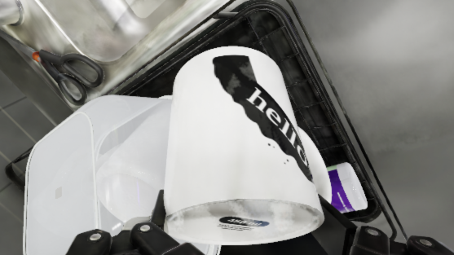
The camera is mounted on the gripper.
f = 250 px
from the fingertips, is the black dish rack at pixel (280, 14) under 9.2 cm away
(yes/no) no
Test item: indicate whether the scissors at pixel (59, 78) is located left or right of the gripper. left
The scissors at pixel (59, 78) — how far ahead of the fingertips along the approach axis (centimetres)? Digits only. 22.8
